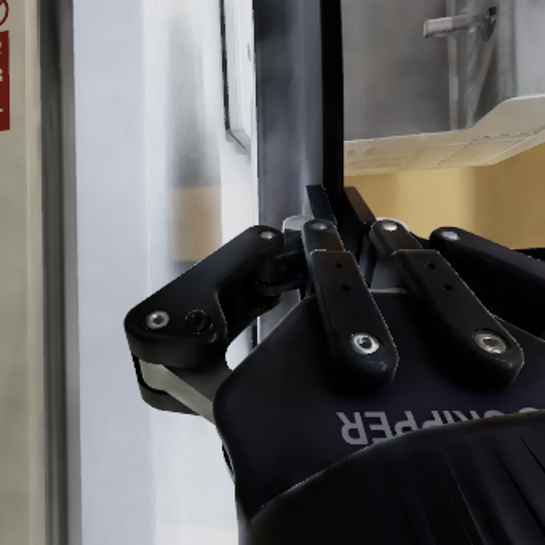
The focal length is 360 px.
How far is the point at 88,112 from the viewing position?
0.204m

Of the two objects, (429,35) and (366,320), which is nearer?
(366,320)

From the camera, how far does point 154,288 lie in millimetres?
206

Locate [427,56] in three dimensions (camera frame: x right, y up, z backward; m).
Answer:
(0.173, 0.246, -0.402)

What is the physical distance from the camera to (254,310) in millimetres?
120

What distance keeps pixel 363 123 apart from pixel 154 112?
0.936ft

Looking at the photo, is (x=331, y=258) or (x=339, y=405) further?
(x=331, y=258)

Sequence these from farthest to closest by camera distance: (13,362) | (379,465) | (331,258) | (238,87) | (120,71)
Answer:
(238,87) > (13,362) > (120,71) > (331,258) > (379,465)

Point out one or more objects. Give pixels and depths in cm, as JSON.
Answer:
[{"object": "coffee machine tray", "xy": [294, 71], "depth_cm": 18.8}]

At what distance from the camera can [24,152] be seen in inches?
8.81

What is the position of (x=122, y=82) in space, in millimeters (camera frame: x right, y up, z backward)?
(-88, 112, -200)

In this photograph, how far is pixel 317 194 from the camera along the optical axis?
0.148m

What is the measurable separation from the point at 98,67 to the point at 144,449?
22.1 cm

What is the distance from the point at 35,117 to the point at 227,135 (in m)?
0.181

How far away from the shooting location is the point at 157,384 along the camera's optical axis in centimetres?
8.8

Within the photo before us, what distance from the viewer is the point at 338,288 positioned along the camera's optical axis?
0.087m

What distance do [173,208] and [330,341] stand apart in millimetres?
183

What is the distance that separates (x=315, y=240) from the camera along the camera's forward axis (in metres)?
0.113
